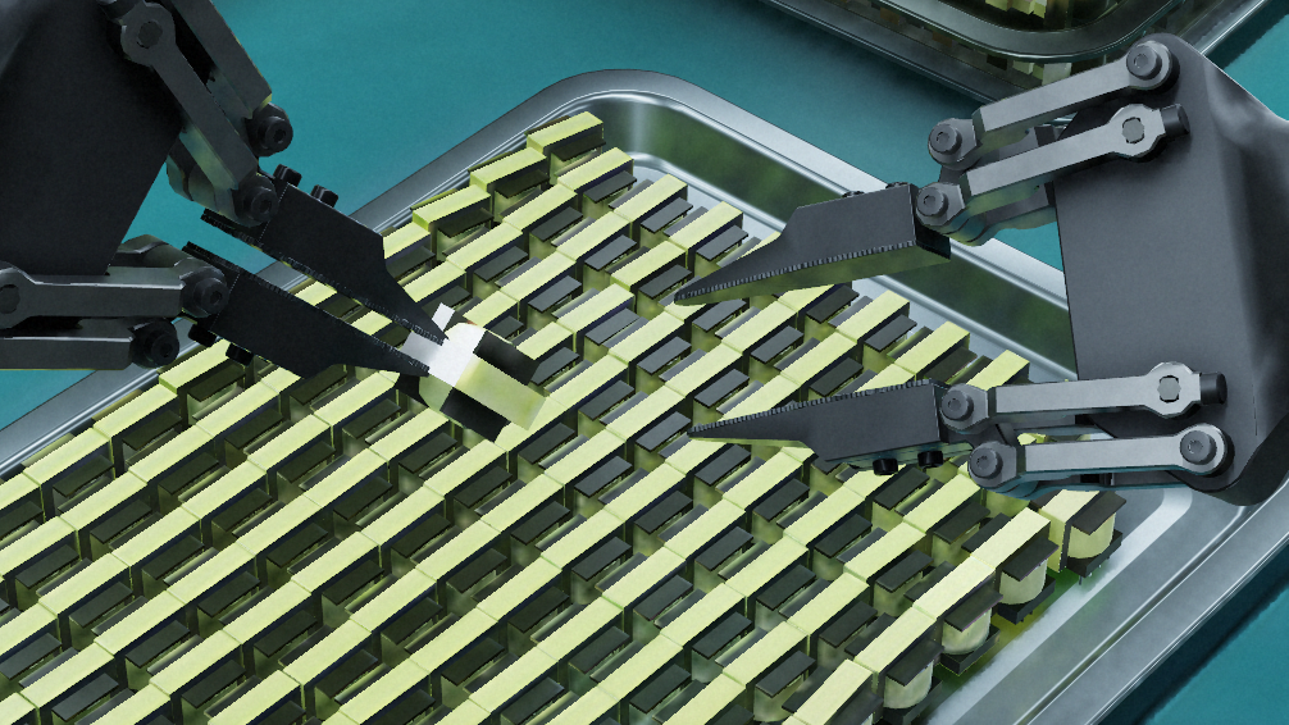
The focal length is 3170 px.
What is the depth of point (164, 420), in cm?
86.3
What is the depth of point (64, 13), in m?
0.546
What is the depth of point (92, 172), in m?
0.559
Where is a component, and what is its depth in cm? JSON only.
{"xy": [484, 386], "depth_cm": 62.6}
